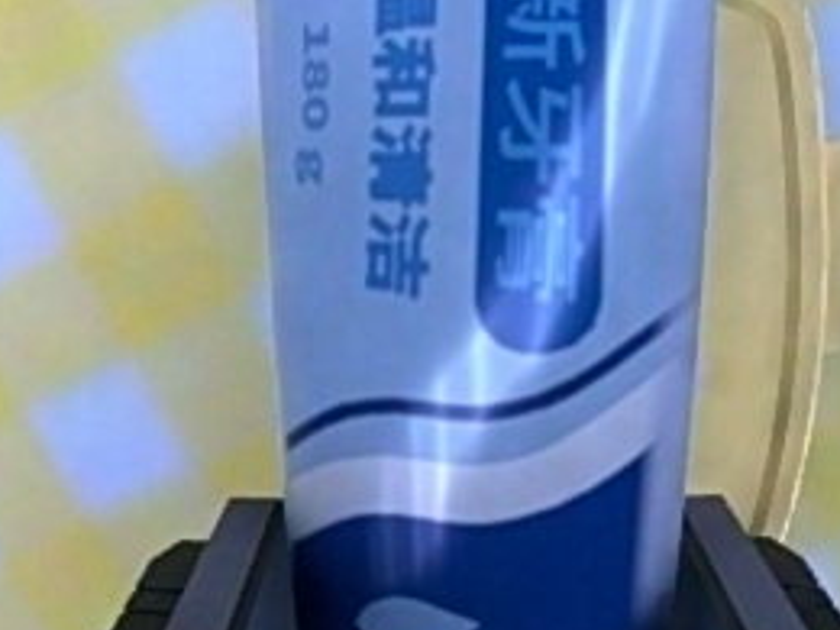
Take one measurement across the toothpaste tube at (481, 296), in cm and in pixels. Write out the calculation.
Real size: about 3.9 cm
Opposite edges: (268, 301), (700, 291)
Size in pixels = sqrt((700 - 268)^2 + (301 - 291)^2) = 432 px
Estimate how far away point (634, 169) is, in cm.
8.3
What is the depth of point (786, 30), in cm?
12.4
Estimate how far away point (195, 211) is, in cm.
19.4
